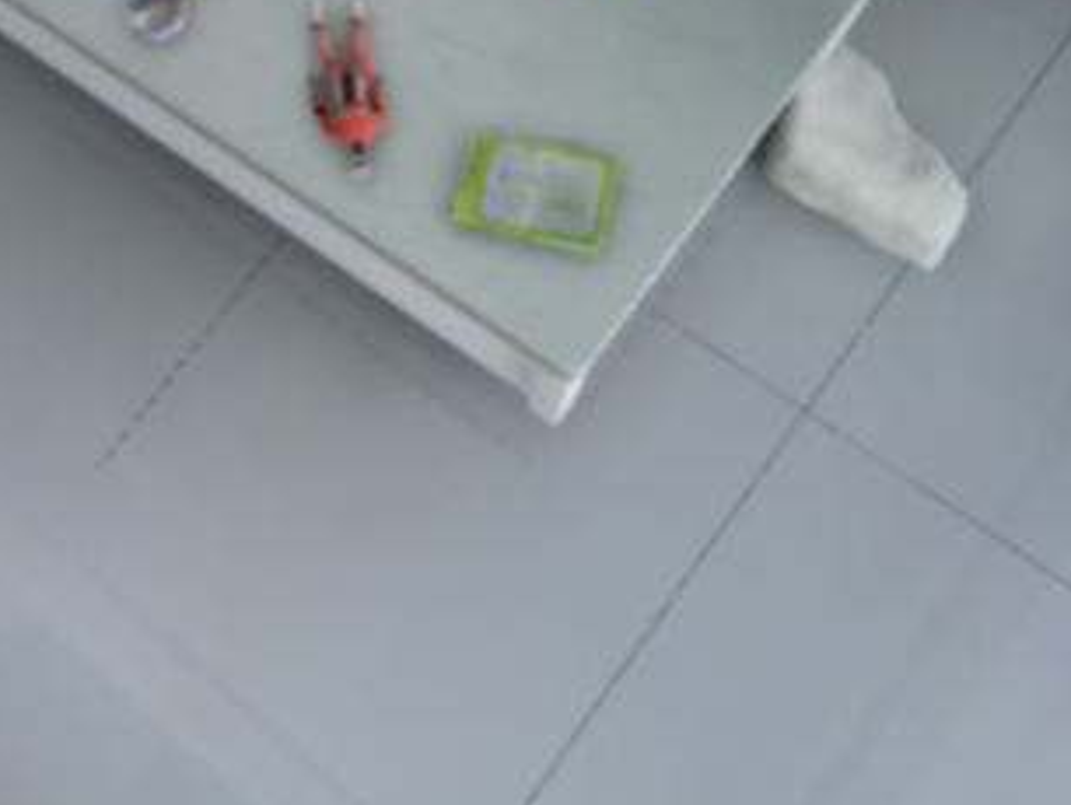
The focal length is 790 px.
Q1. How broad is the green box located at [558, 194]?
A1. 94 mm

Q2. length the green box located at [558, 194] please
A2. 140 mm

